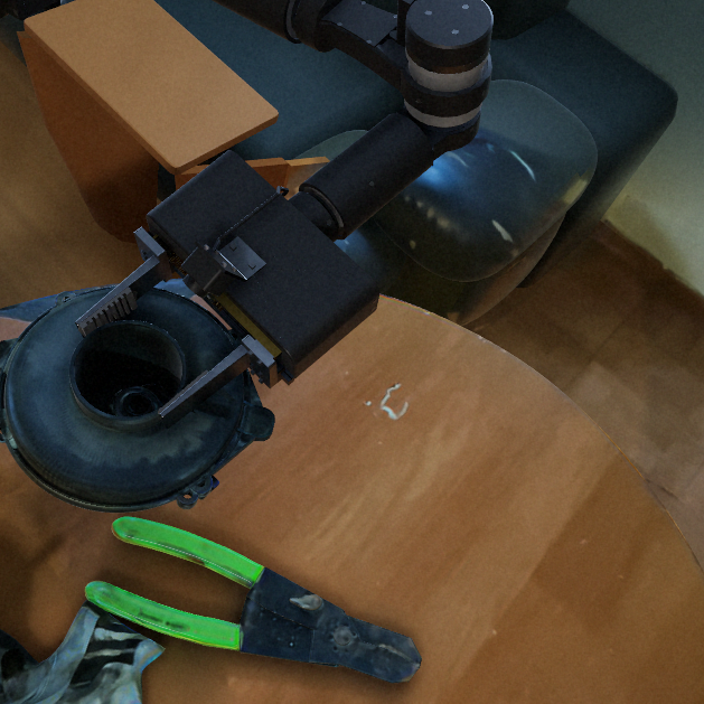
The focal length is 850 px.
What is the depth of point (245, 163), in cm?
57.3
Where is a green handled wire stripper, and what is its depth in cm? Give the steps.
Location: (307, 630)
Endpoints: (242, 652), (274, 572)
Size in the image = sqrt((274 - 242)^2 + (652 - 572)^2) = 86 px
True size ≈ 5.4 cm
Distance from the camera = focal length * true size / size in the image = 850 * 5.4 / 86 = 53.4 cm
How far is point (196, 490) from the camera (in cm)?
51.6
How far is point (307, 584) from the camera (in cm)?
58.5
